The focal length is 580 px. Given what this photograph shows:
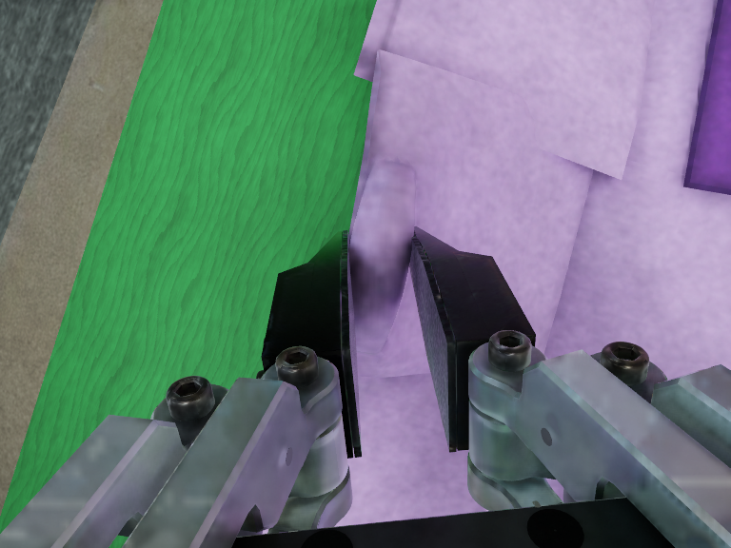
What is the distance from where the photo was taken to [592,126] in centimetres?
17.2

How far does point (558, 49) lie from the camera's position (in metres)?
0.171

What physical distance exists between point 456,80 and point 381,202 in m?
0.055

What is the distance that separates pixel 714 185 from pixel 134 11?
0.343 m

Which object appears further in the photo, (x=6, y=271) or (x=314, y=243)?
(x=6, y=271)

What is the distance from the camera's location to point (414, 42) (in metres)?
0.161

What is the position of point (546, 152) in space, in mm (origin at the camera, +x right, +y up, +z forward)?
(53, 36, 171)

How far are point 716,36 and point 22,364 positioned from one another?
1.335ft

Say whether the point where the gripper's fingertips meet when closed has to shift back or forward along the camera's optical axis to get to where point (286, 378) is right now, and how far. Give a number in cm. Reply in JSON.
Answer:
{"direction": "back", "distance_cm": 6.8}

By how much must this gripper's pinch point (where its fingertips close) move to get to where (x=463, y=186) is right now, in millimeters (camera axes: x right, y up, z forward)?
(23, 15, 16)

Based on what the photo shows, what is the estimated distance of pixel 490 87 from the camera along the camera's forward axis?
162 mm

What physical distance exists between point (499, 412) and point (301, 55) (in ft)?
0.608

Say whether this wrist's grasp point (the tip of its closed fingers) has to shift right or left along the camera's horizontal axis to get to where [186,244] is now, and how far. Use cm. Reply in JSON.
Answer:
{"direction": "left", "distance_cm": 7.5}

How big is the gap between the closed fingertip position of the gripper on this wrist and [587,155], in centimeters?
7.6

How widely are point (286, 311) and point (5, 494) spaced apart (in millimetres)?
386

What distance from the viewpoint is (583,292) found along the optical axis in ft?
0.588

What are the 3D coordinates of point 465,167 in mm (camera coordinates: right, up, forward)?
(27, 28, 155)

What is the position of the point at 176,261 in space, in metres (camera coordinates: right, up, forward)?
(-0.076, 0.005, 0.235)

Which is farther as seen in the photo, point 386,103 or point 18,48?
point 18,48

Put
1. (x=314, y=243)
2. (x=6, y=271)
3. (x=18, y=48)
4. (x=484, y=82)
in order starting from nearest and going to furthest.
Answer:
(x=484, y=82)
(x=314, y=243)
(x=6, y=271)
(x=18, y=48)

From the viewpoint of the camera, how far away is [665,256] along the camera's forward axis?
17.3 cm

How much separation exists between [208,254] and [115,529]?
0.186 m

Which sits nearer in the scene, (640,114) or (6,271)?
(640,114)

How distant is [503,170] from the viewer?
164 mm

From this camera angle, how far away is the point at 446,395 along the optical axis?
8.7cm

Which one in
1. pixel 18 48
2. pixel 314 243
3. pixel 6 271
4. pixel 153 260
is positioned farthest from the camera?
pixel 18 48

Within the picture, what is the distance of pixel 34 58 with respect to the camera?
1.339 ft
